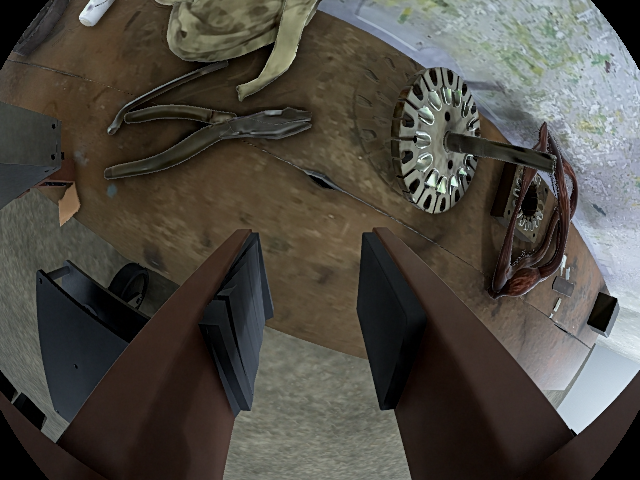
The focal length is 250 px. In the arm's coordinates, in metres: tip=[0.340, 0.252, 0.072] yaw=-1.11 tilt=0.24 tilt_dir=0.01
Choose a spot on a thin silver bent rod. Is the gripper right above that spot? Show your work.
Thin silver bent rod: at (154, 92)
Going straight down, the gripper lands at: (294, 222)
Error right in the image ≈ -0.142 m
Error up in the image ≈ 0.139 m
Image right, in the arm's axes = (cos(yaw), sin(yaw)) = (cos(-1.11), sin(-1.11)) = (0.445, -0.896)
Image up, in the arm's axes = (-sin(yaw), cos(yaw)) = (0.896, 0.445)
Move = error right × image right + error up × image up = -0.142 × (0.445, -0.896) + 0.139 × (0.896, 0.445) = (0.061, 0.189) m
New position = tip + move = (0.340, 0.252) + (0.061, 0.189) = (0.401, 0.441) m
Distance to move = √(0.061² + 0.189²) = 0.199 m
Lined up (within 0.02 m)? 0.199 ≥ 0.02, so no
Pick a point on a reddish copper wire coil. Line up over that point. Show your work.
Reddish copper wire coil: at (524, 276)
Going straight down, the gripper lands at: (294, 222)
Error right in the image ≈ 0.282 m
Error up in the image ≈ -0.068 m
Image right, in the arm's axes = (cos(yaw), sin(yaw)) = (cos(-1.11), sin(-1.11)) = (0.445, -0.896)
Image up, in the arm's axes = (-sin(yaw), cos(yaw)) = (0.896, 0.445)
Move = error right × image right + error up × image up = 0.282 × (0.445, -0.896) + (-0.068) × (0.896, 0.445) = (0.065, -0.283) m
New position = tip + move = (0.340, 0.252) + (0.065, -0.283) = (0.405, -0.031) m
Distance to move = √(0.065² + (-0.283)²) = 0.290 m
Lined up before moving (within 0.02 m)? 0.290 ≥ 0.02, so no
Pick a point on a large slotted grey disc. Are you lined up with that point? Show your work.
Large slotted grey disc: at (434, 145)
Going straight down, the gripper lands at: (294, 222)
Error right in the image ≈ 0.118 m
Error up in the image ≈ 0.069 m
Image right, in the arm's axes = (cos(yaw), sin(yaw)) = (cos(-1.11), sin(-1.11)) = (0.445, -0.896)
Image up, in the arm's axes = (-sin(yaw), cos(yaw)) = (0.896, 0.445)
Move = error right × image right + error up × image up = 0.118 × (0.445, -0.896) + 0.069 × (0.896, 0.445) = (0.114, -0.075) m
New position = tip + move = (0.340, 0.252) + (0.114, -0.075) = (0.454, 0.177) m
Distance to move = √(0.114² + (-0.075)²) = 0.136 m
Lined up (within 0.02 m)? 0.136 ≥ 0.02, so no
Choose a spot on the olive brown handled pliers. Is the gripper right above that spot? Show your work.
Olive brown handled pliers: at (262, 124)
Going straight down, the gripper lands at: (294, 222)
Error right in the image ≈ -0.027 m
Error up in the image ≈ 0.088 m
Image right, in the arm's axes = (cos(yaw), sin(yaw)) = (cos(-1.11), sin(-1.11)) = (0.445, -0.896)
Image up, in the arm's axes = (-sin(yaw), cos(yaw)) = (0.896, 0.445)
Move = error right × image right + error up × image up = -0.027 × (0.445, -0.896) + 0.088 × (0.896, 0.445) = (0.067, 0.063) m
New position = tip + move = (0.340, 0.252) + (0.067, 0.063) = (0.407, 0.315) m
Distance to move = √(0.067² + 0.063²) = 0.092 m
Lined up (within 0.02 m)? 0.092 ≥ 0.02, so no
